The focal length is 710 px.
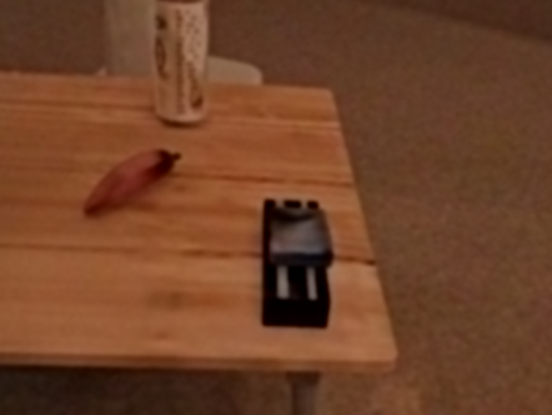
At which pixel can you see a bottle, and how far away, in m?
[190, 69], 0.883 m

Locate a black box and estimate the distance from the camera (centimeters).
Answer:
(290, 294), 58.4 centimeters

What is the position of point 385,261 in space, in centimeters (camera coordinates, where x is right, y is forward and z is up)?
(23.2, 150.0, -11.5)

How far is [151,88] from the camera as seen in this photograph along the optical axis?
1.036 meters

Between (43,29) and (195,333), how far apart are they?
2.369m

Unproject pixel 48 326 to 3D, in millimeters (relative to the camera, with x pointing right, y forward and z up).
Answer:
(-183, 576, -96)

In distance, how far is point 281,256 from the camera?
608 millimetres

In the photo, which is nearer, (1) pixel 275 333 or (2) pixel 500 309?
(1) pixel 275 333

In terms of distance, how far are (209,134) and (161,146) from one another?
7.0cm

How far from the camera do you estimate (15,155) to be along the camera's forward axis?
82.8cm

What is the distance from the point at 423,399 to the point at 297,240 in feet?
2.119

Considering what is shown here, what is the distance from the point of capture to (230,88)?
1.058m

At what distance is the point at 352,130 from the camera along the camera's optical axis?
2083 mm

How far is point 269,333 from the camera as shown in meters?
0.586

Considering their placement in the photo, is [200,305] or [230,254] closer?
[200,305]

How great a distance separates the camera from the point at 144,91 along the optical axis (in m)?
1.022

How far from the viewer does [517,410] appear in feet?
3.757

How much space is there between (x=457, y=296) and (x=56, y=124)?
85.8 centimetres

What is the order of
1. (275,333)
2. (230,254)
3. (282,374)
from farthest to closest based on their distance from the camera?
(282,374) → (230,254) → (275,333)
